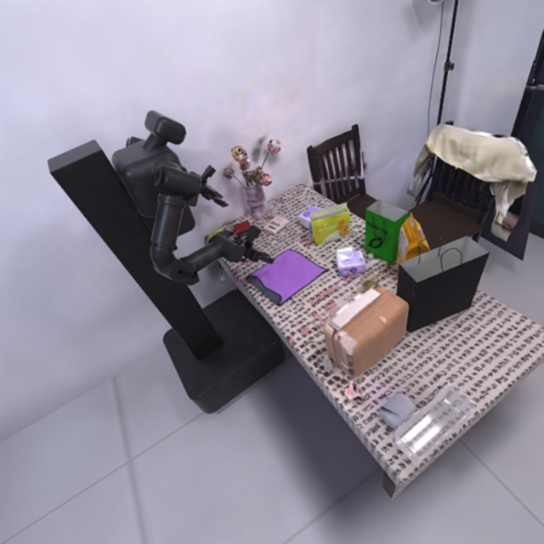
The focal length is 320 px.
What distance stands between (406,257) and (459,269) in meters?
0.253

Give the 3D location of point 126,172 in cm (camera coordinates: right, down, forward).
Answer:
(-50.8, -34.8, 111.4)

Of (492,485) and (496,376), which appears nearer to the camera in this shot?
(496,376)

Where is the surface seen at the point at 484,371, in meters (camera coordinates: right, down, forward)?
(0.739, 0.344, 1.110)

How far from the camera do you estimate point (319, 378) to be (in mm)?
1228

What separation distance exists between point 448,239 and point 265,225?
1117 millimetres

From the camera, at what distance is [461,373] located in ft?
3.677

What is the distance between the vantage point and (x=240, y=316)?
2.066 m

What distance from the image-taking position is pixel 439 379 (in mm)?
1124

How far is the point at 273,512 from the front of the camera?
5.188 feet

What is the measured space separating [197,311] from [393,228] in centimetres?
104.6

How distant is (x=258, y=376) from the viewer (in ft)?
6.410

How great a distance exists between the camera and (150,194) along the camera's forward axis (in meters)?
1.178

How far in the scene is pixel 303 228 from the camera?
6.123 feet

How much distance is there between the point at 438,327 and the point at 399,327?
0.718 ft

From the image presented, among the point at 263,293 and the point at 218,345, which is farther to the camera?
the point at 218,345

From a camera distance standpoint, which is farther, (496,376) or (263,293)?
(263,293)
